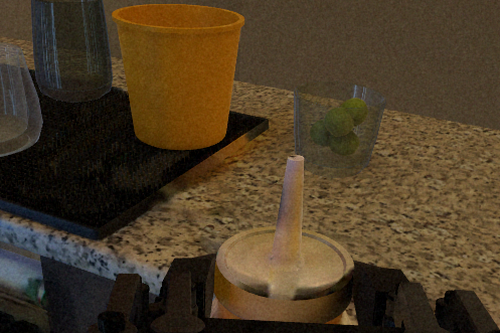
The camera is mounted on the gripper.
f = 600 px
Q: how far to the orange plastic tub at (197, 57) from gripper tips in each direction
Report lengths in cm. Digits only. Positive means left and down and forward.
A: [6.5, -8.9, 32.4]
